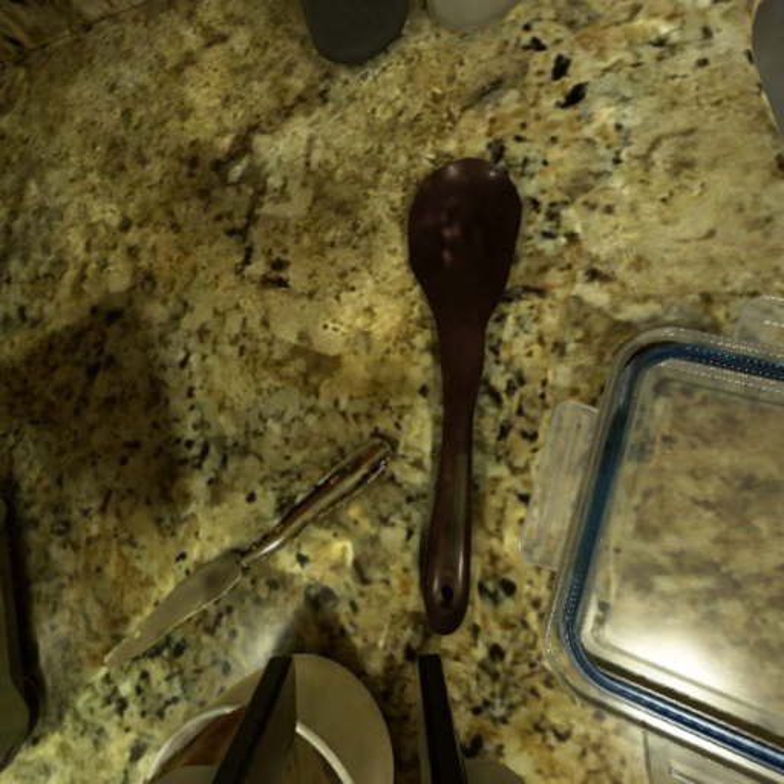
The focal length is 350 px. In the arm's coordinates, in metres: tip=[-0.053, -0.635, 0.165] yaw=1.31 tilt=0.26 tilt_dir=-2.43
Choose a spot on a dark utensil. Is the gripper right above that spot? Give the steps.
Dark utensil: pixel (467, 285)
Going straight down, the gripper lands at: (412, 570)
Offset right in the image ≈ 0.035 m
Offset up in the image ≈ 0.159 m
Image right, in the arm's axes = (cos(yaw), sin(yaw)) = (cos(1.31), sin(1.31)) = (0.258, 0.966)
Image up, in the arm's axes = (-sin(yaw), cos(yaw)) = (-0.966, 0.258)
Move = offset right × image right + offset up × image up = 0.035 × (0.258, 0.966) + 0.159 × (-0.966, 0.258) = (-0.145, 0.075) m
Target = tip + move = (-0.053, -0.635) + (-0.145, 0.075) = (-0.198, -0.560) m
Length of the move = √((-0.145)² + 0.075²) = 0.163 m
Lined up (within 0.02 m)? 0.163 ≥ 0.02, so no
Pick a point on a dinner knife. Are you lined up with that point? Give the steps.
Dinner knife: pixel (216, 584)
Going straight down, the gripper lands at: (412, 570)
Offset right in the image ≈ -0.118 m
Offset up in the image ≈ -0.015 m
Image right, in the arm's axes = (cos(yaw), sin(yaw)) = (cos(1.31), sin(1.31)) = (0.258, 0.966)
Image up, in the arm's axes = (-sin(yaw), cos(yaw)) = (-0.966, 0.258)
Move = offset right × image right + offset up × image up = -0.118 × (0.258, 0.966) + (-0.015) × (-0.966, 0.258) = (-0.016, -0.118) m
Target = tip + move = (-0.053, -0.635) + (-0.016, -0.118) = (-0.069, -0.753) m
Length of the move = √((-0.016)² + (-0.118)²) = 0.119 m
Lined up (within 0.02 m)? 0.119 ≥ 0.02, so no
